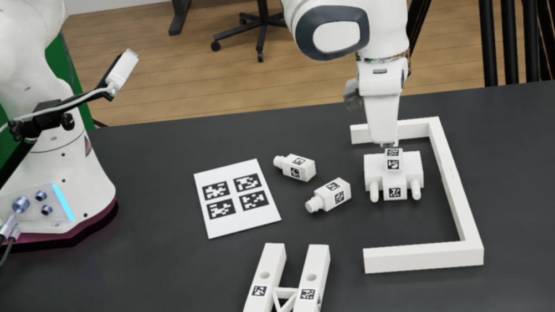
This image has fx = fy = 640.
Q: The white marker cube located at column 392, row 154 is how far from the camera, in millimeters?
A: 1102 mm.
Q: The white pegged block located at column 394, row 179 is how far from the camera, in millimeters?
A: 1092 mm.
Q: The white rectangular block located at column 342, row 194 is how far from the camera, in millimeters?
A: 1101 mm.
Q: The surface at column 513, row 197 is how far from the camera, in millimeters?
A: 1058 mm.
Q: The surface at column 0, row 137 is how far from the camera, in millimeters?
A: 1893 mm.
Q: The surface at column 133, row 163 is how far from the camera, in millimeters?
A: 1326 mm.
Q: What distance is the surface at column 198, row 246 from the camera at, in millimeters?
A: 1067 mm.
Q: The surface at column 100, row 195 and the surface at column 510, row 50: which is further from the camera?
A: The surface at column 510, row 50.
